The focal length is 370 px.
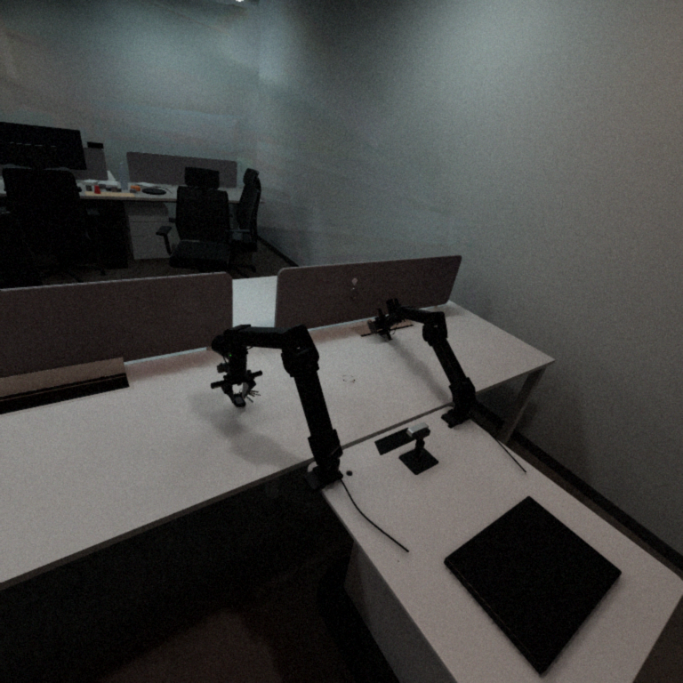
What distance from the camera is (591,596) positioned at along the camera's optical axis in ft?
2.826

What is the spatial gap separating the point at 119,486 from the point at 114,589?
77.6 centimetres

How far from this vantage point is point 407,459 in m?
1.196

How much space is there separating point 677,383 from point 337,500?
1754mm

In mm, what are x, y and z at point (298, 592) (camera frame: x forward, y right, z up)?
(1495, -176, -1023)

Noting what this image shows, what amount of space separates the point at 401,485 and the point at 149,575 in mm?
1132

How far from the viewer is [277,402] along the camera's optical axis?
52.81 inches

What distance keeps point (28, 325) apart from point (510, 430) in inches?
91.55

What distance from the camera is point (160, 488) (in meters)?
0.980

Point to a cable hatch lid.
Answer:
(48, 381)

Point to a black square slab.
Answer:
[526,553]

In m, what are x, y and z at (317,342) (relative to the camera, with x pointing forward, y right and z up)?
(1.742, -0.112, -0.006)

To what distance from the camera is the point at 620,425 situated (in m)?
1.956

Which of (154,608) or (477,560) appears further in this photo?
(154,608)

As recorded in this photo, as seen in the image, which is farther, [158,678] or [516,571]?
[158,678]

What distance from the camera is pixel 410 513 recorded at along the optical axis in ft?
3.357

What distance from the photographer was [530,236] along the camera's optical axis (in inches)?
85.33

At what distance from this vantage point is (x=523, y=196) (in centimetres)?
216.1

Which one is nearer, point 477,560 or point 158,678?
point 477,560
